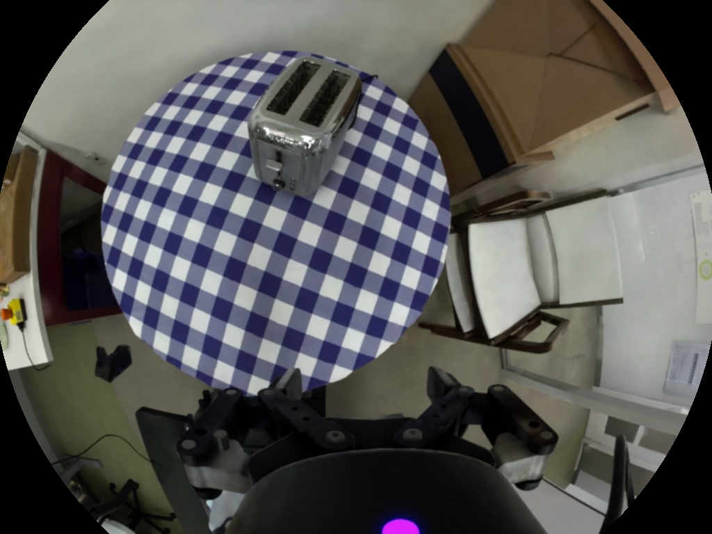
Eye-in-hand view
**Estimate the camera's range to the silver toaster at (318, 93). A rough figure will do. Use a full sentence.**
The estimated depth of the silver toaster at (318, 93) from the camera is 14 inches.

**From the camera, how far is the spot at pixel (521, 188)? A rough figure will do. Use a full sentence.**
The camera is separated from the spot at pixel (521, 188) by 41 inches.

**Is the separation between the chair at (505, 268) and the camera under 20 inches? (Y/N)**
N

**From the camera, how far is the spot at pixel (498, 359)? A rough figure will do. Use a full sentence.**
The distance between the lens and the spot at pixel (498, 359) is 59 inches.

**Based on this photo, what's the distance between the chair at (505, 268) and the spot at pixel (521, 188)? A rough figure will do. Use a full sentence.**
distance from the chair at (505, 268) to the spot at pixel (521, 188) is roughly 21 inches

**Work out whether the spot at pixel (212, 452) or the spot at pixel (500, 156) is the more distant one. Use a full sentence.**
Comparing how far the spot at pixel (212, 452) and the spot at pixel (500, 156) are from the camera, the farther is the spot at pixel (500, 156).

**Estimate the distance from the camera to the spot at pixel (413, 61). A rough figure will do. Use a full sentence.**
The distance from the camera to the spot at pixel (413, 61) comes out to 30 inches.

